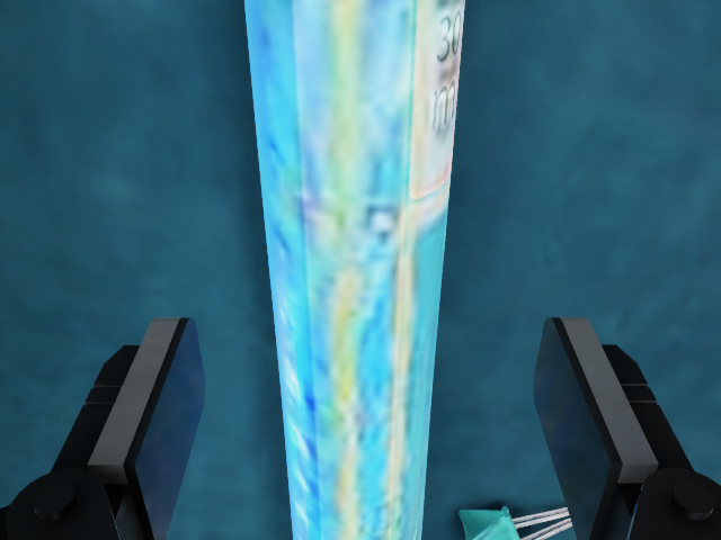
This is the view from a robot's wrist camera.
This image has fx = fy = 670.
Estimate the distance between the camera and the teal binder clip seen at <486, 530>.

about 10.3 inches

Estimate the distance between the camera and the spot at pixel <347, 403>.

about 6.9 inches

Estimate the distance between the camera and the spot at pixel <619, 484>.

about 3.8 inches

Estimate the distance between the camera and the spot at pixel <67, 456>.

about 4.0 inches

